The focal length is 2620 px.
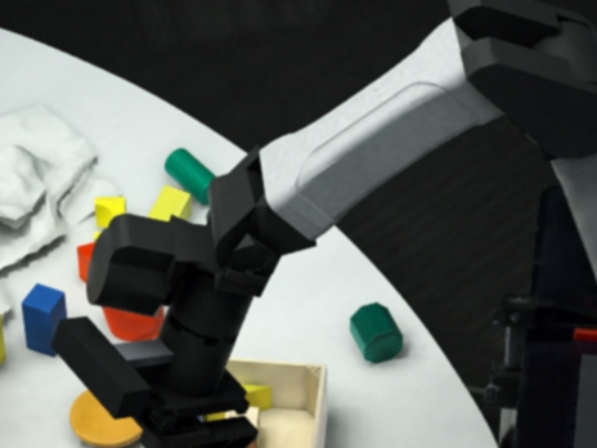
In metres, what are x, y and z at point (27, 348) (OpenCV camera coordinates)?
(-0.250, 0.115, 2.422)

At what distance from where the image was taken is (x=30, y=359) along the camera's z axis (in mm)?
2414

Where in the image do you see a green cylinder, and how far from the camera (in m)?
(183, 171), 2.566 m

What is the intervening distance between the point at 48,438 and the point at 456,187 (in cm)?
136.6

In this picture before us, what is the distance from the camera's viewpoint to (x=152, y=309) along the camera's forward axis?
1.933m

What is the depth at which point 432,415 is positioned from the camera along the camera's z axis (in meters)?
2.364

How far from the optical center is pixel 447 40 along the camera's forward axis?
182.9 cm

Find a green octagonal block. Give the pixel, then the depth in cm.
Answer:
(380,325), 239.2 cm

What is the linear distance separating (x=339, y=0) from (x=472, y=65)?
7.012ft

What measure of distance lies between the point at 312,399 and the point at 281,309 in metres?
0.144

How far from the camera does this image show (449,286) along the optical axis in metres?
3.472

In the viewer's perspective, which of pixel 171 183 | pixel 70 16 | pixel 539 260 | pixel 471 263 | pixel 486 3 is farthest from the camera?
pixel 70 16

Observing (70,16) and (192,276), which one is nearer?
(192,276)

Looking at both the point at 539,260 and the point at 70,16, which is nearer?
the point at 539,260

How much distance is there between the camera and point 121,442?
7.594ft

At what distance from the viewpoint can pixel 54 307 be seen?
7.810 feet

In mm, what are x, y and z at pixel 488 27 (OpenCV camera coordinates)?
(133, -138, 1841)

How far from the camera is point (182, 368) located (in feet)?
6.447

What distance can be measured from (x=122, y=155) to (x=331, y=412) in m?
0.404
